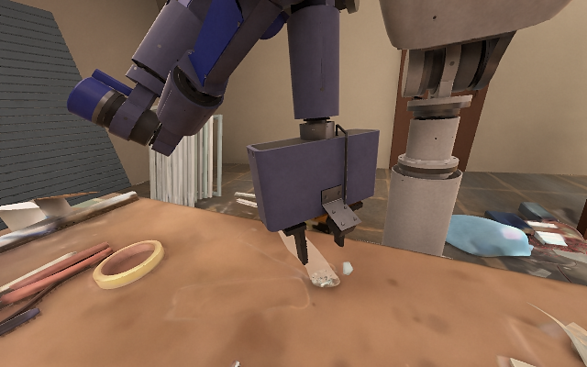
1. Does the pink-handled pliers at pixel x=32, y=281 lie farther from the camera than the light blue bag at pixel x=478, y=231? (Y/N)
N
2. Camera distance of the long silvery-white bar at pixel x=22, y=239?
17.3 in
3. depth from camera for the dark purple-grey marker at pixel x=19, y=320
9.8 in
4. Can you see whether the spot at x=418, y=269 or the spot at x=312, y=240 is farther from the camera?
The spot at x=312, y=240
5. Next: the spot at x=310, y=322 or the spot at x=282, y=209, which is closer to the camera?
The spot at x=282, y=209
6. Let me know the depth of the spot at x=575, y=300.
8.5 in
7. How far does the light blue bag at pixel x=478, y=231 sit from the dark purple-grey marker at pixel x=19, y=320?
77.2 in
